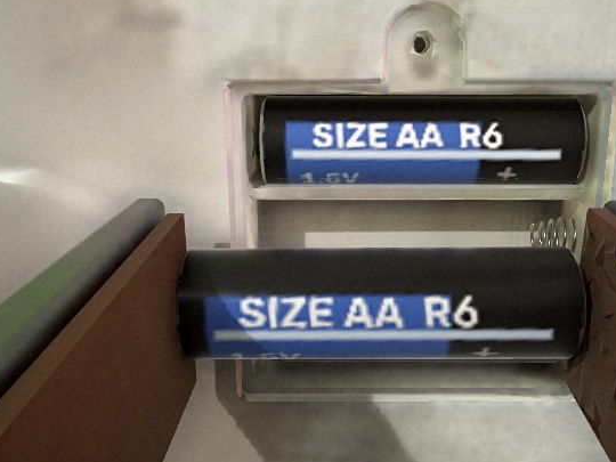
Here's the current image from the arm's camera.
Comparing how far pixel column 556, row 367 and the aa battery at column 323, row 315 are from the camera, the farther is pixel column 556, row 367.
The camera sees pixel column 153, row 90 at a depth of 9.4cm.
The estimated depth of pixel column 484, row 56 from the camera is 9.0cm.
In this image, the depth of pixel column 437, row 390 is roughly 10.6cm.
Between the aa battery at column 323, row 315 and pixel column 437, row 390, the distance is 3.8cm.
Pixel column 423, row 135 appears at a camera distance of 9.7cm.
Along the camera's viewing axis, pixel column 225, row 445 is 10.8cm out.
